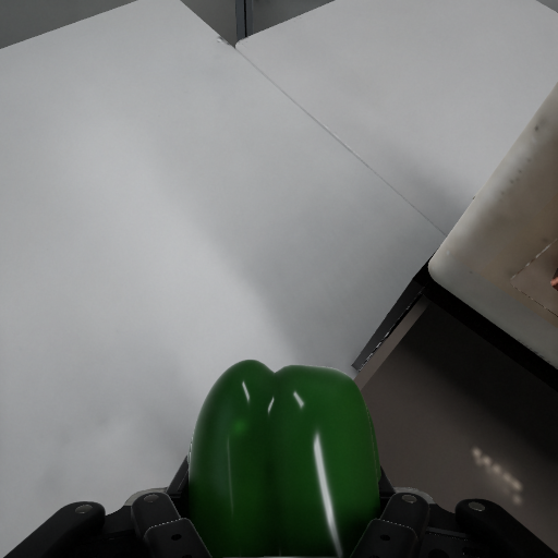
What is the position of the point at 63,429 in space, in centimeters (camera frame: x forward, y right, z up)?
(40.8, -21.5, -15.1)

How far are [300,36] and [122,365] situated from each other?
2.087 feet

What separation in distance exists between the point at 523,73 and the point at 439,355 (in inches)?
25.06

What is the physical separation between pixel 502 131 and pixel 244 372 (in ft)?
2.184

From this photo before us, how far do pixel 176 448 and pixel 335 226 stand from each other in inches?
12.75

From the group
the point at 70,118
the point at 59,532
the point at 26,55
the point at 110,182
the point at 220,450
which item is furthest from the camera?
the point at 26,55

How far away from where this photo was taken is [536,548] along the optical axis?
0.101 meters

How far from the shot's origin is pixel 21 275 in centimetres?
48.6

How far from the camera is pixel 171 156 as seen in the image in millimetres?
582

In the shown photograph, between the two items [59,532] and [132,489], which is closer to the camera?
[59,532]

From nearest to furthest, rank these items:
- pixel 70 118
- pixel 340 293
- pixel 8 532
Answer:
pixel 8 532, pixel 340 293, pixel 70 118

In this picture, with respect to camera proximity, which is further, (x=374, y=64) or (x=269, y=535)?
(x=374, y=64)

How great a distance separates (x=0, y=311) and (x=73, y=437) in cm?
17.6

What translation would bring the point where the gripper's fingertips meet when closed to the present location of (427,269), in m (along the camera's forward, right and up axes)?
(0.091, 0.097, 0.089)

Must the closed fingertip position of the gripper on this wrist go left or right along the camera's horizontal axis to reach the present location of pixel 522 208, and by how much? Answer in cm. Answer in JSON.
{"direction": "right", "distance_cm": 11.1}

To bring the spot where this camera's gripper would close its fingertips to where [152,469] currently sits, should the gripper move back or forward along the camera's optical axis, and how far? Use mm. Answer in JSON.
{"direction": "forward", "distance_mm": 218}

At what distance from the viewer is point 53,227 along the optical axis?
1.703 ft

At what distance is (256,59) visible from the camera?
69.3 centimetres

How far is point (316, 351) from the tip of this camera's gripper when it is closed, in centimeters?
28.2

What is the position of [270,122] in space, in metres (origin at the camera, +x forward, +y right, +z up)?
(0.622, -0.012, 0.239)

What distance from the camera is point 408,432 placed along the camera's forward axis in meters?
0.303

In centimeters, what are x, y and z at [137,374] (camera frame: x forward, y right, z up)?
(43.6, -15.1, -10.2)

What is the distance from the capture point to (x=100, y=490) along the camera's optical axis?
38.4 centimetres

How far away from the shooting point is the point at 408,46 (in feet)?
2.396

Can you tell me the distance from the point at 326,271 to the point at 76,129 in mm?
426

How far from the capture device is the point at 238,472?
127 millimetres

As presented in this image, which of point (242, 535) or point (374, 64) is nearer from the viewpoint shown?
point (242, 535)
